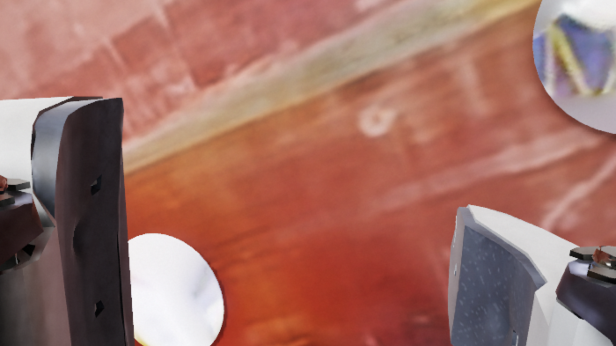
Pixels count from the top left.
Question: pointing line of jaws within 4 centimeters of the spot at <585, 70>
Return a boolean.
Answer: false

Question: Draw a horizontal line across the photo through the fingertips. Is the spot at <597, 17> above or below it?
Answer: The spot at <597, 17> appears above the fingertips in the photo.

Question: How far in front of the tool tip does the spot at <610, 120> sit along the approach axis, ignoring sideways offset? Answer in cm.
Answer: About 4.0 centimeters along the axis.

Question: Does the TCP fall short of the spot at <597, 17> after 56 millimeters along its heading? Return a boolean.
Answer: false

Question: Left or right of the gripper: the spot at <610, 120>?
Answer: From what I can see, right.

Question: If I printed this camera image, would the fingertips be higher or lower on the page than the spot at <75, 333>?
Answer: In the camera image, the fingertips appear higher than the spot at <75, 333>.

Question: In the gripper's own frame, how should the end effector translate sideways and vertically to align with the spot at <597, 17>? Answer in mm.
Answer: Go 77 millimeters to the right and 42 millimeters up.

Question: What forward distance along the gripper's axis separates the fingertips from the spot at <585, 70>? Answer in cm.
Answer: Roughly 4.3 centimeters.

